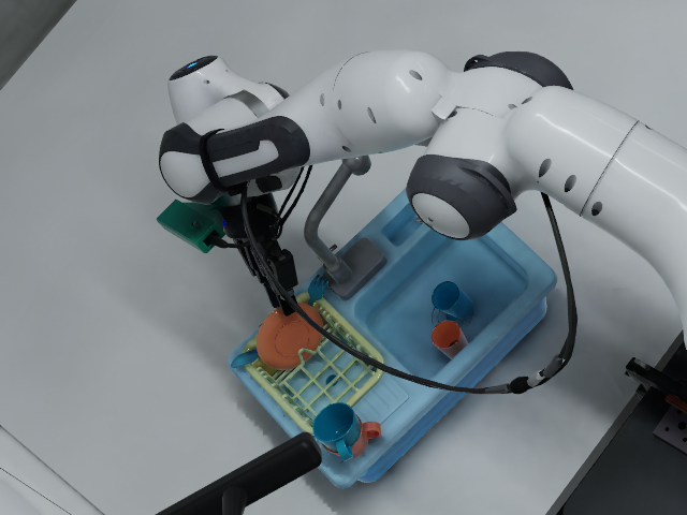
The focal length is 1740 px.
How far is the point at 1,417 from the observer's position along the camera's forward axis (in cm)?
257.2

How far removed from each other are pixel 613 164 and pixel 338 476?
706 millimetres

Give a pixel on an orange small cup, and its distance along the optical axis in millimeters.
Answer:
[447,332], 2275 millimeters

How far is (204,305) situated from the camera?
2525 mm

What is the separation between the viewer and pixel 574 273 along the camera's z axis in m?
2.322

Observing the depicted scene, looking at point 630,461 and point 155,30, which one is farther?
point 155,30

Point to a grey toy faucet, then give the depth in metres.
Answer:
(348, 280), 2.311 metres

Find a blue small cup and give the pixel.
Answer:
[455, 306]

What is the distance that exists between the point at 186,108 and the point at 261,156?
229mm

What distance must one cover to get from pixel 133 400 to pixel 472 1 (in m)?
0.772

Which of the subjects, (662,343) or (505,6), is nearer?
(662,343)

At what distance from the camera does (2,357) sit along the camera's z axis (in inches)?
103.21

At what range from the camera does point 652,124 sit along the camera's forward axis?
2.379 metres

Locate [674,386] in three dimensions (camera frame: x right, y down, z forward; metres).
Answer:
(0.389, 0.152, 2.042)

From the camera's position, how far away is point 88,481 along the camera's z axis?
246.5cm

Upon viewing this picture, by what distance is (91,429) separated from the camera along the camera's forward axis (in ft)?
8.208

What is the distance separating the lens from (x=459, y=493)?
2.242 meters

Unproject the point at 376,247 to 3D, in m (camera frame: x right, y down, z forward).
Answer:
(0.044, -0.014, 2.321)

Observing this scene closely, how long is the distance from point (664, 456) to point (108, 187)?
104.5 centimetres

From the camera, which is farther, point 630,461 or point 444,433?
point 444,433

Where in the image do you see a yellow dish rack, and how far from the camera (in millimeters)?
(256, 369), 2314 millimeters
